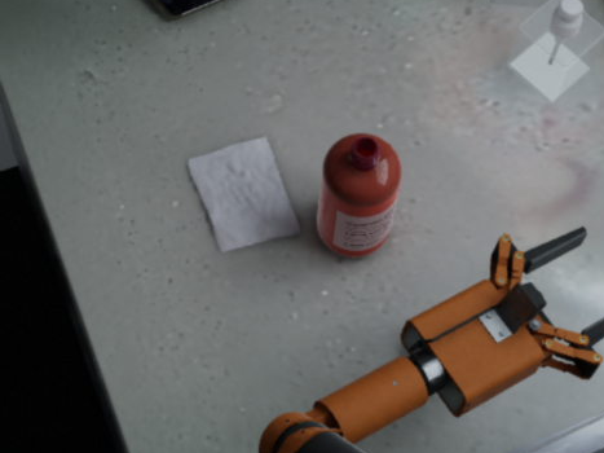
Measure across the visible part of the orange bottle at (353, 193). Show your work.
Real span ~ 6.7 cm
Opposite edges: (320, 189), (396, 200)
Span in pixels = sqrt((396 - 320)**2 + (200 - 189)**2) = 77 px
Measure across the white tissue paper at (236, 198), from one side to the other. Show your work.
Real span ~ 7.5 cm
Opposite edges: (207, 209), (281, 182)
Span in pixels = sqrt((281 - 207)**2 + (209 - 182)**2) = 79 px
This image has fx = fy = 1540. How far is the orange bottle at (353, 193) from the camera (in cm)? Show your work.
Distance = focal length * real span / span in pixels = 1540 * 6.7 / 77 = 134.0 cm
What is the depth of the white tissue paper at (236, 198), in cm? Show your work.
Distance = focal length * real span / span in pixels = 1540 * 7.5 / 79 = 146.2 cm
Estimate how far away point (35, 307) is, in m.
1.81
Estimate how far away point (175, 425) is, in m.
1.34
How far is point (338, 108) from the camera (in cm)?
150.0
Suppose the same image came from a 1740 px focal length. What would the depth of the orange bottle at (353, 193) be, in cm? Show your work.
Distance = focal length * real span / span in pixels = 1740 * 6.7 / 77 = 151.4 cm
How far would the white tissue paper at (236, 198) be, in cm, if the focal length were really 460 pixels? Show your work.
Distance = focal length * real span / span in pixels = 460 * 7.5 / 79 = 43.7 cm
